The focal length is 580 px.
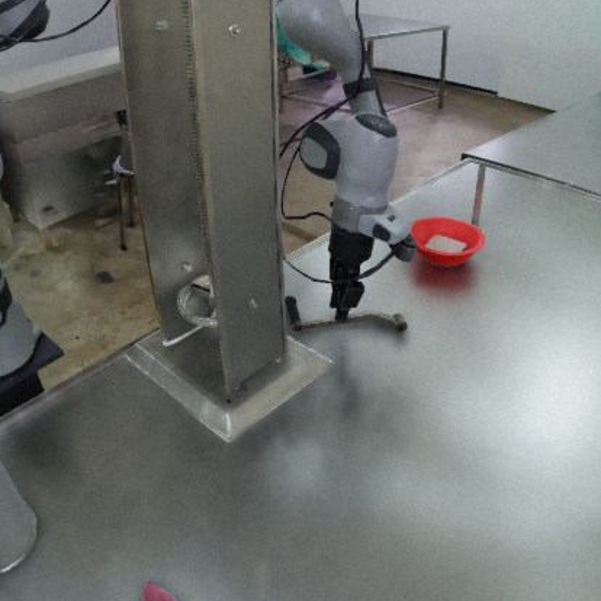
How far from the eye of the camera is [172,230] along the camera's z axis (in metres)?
0.892

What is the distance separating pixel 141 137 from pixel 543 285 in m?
0.855

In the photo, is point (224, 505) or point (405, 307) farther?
point (405, 307)

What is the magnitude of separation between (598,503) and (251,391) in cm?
54.2

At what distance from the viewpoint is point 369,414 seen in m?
0.874

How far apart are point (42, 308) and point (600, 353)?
233.6 centimetres

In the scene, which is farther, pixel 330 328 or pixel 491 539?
pixel 330 328

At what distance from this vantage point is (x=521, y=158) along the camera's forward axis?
5.811 feet

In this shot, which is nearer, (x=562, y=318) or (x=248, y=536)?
(x=248, y=536)

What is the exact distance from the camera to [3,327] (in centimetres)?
91.3

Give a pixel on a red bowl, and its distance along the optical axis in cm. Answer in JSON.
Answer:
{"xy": [437, 227], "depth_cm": 130.1}

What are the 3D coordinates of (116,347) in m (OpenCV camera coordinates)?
(-0.750, 0.196, 2.279)

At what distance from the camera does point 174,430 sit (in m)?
0.855

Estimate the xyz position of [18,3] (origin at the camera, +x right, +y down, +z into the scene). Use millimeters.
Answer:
(-510, -515, 848)

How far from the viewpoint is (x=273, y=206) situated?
31.75 inches

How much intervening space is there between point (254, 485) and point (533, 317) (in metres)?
0.633

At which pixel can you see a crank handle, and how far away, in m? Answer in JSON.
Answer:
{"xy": [399, 321], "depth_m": 1.024}

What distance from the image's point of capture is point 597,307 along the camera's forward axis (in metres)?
1.079

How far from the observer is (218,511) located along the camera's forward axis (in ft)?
2.401
